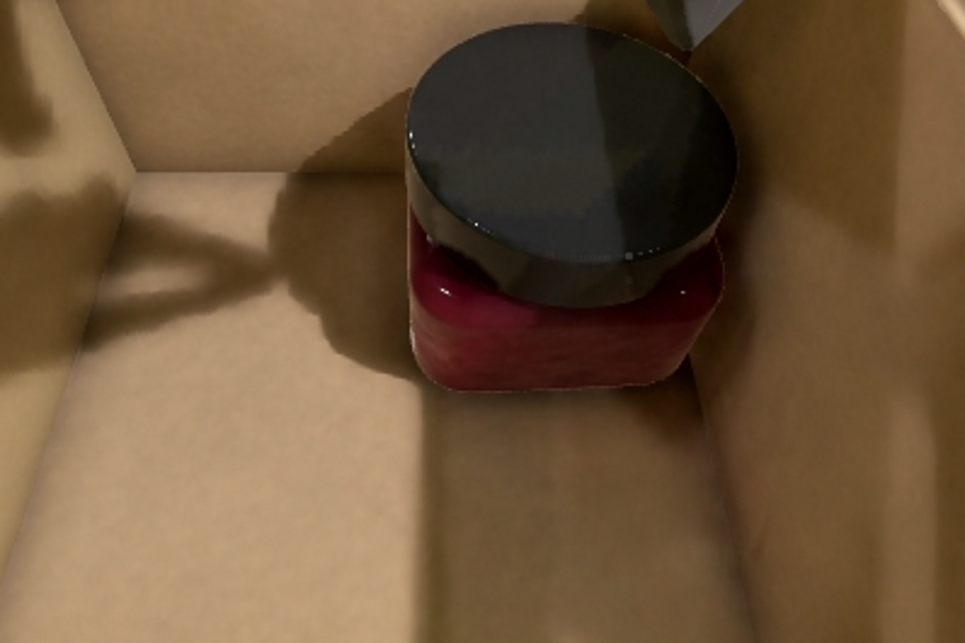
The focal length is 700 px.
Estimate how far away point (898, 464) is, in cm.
12.2
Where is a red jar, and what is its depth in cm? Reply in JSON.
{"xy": [621, 338], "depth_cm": 18.1}
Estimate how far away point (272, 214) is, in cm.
23.3
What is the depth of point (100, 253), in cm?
21.1
